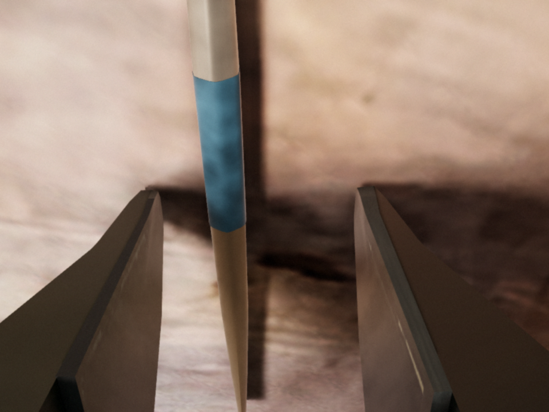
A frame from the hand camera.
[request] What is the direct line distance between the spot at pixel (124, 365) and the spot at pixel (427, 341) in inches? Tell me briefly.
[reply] That's roughly 2.2 inches.
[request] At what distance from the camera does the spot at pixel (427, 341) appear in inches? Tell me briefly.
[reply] Approximately 3.5 inches.
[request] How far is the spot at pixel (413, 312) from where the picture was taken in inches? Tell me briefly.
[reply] Roughly 3.8 inches.
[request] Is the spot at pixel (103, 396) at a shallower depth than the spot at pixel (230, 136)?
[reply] yes
